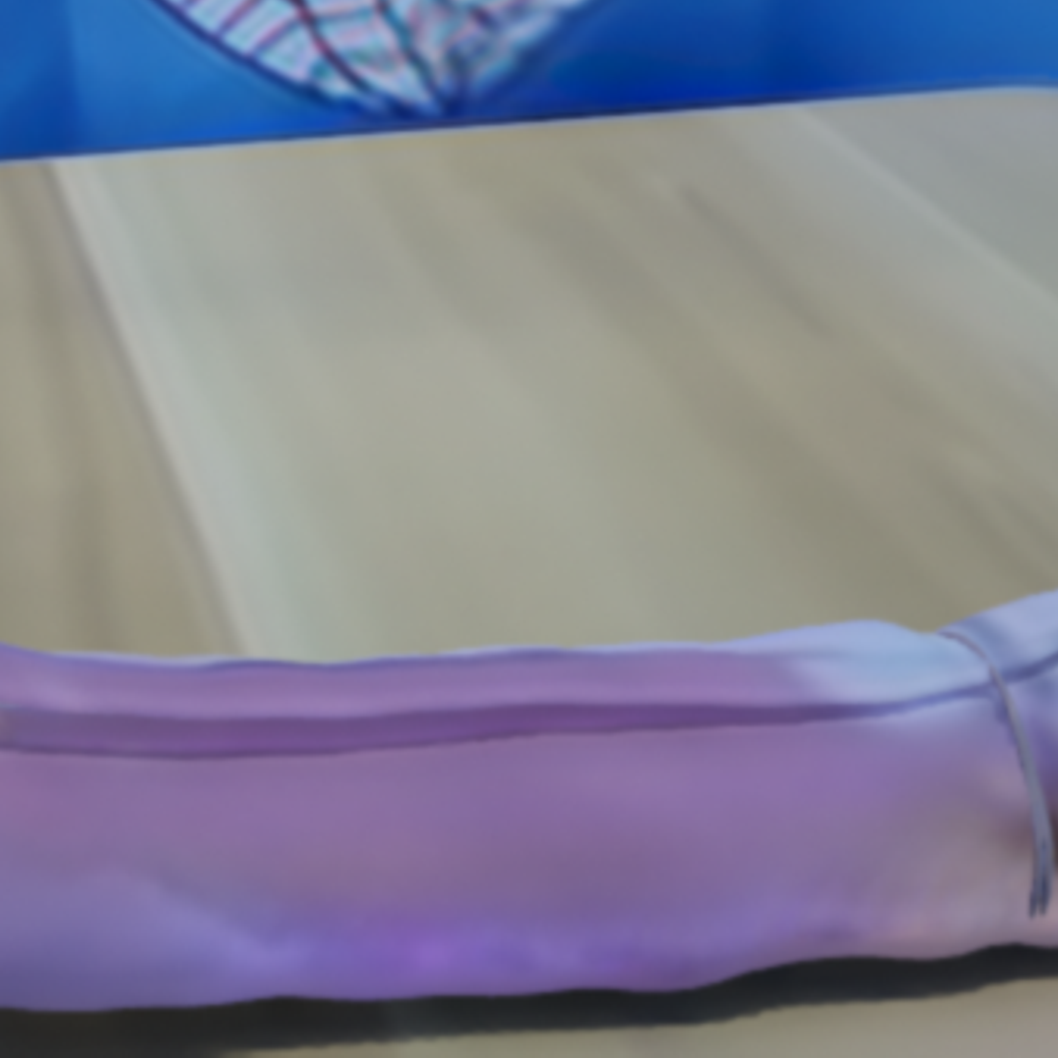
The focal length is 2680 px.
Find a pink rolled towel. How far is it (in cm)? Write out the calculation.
Pixel: (179, 796)
Endpoints: (670, 642), (700, 985)
Apparent size = √((700 - 670)² + (985 - 642)²) = 344 px
Actual size ≈ 3.8 cm
Depth = focal length · actual size / apparent size = 2680 · 3.8 / 344 = 29.6 cm
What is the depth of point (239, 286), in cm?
52.2
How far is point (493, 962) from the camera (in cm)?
29.4
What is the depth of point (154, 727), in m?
0.298
